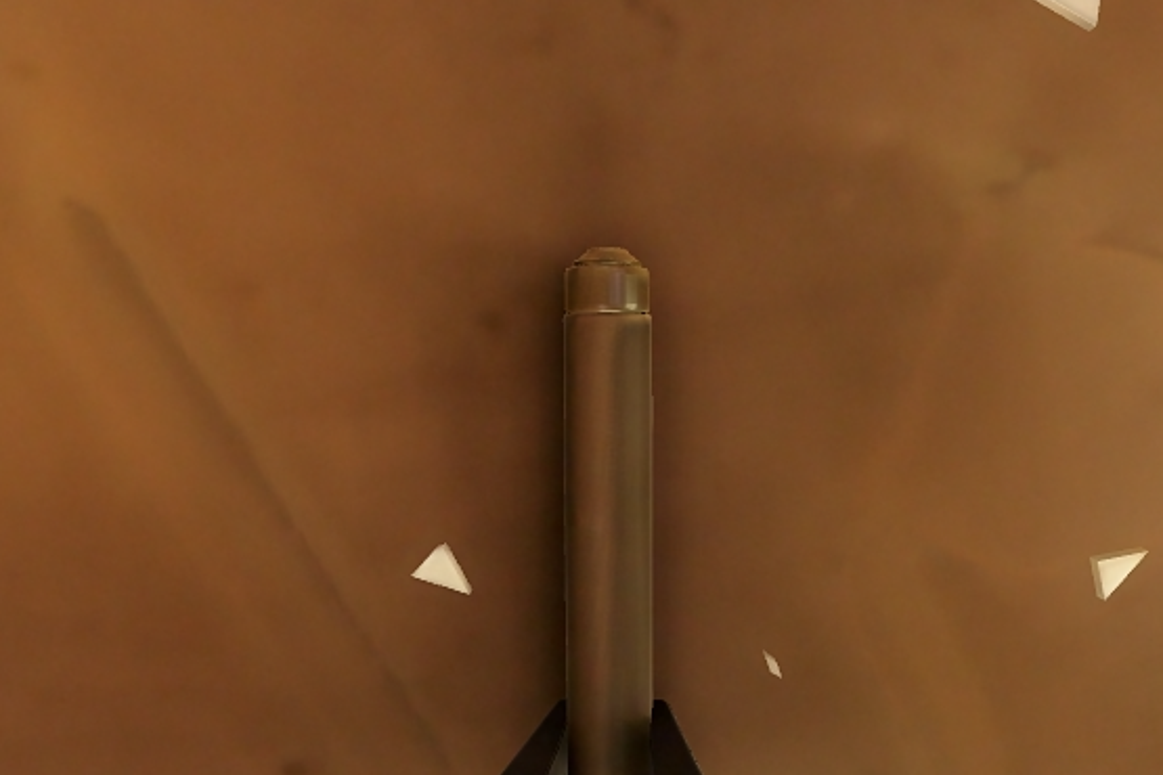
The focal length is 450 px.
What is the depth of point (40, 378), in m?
0.083
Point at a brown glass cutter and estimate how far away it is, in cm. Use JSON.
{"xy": [621, 773], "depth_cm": 7.1}
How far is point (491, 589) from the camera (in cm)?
8.5
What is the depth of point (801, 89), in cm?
7.8
